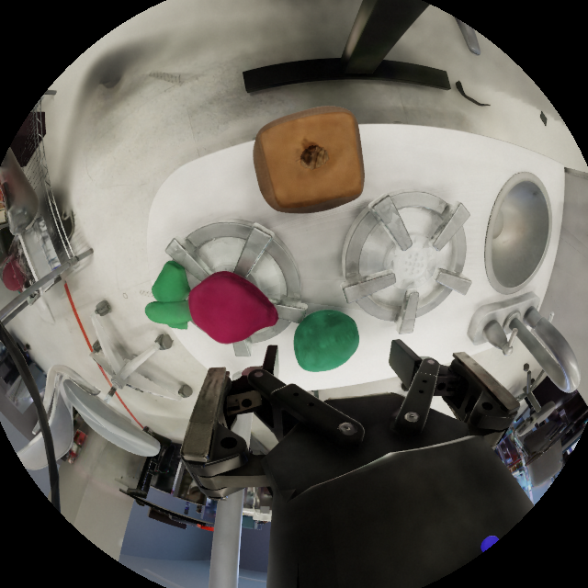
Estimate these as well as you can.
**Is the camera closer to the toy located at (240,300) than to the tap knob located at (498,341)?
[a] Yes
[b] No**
[a]

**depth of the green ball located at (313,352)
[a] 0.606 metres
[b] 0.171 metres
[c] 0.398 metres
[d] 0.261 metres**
[b]

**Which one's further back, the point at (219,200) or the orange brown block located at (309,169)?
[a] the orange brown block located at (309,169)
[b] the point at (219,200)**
[b]

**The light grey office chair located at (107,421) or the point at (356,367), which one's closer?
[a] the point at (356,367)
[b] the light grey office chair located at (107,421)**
[a]

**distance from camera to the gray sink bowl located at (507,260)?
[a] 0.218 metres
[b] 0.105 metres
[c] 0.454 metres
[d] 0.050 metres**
[a]

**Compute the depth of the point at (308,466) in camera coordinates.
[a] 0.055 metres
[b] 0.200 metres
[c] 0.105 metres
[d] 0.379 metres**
[a]

